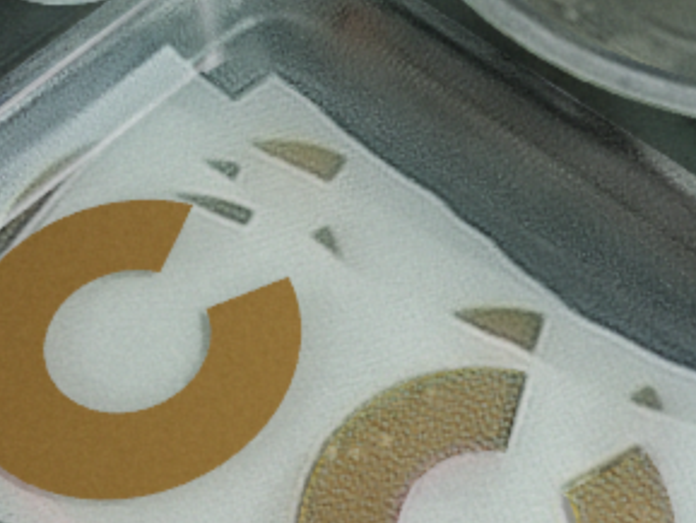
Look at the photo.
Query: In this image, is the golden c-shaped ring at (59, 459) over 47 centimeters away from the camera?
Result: no
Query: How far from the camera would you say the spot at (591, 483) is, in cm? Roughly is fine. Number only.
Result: 28
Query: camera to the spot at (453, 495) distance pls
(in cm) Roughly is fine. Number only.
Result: 28
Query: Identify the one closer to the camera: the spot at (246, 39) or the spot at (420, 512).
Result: spot at (420, 512)
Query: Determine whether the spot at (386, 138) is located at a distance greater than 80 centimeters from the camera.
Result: no
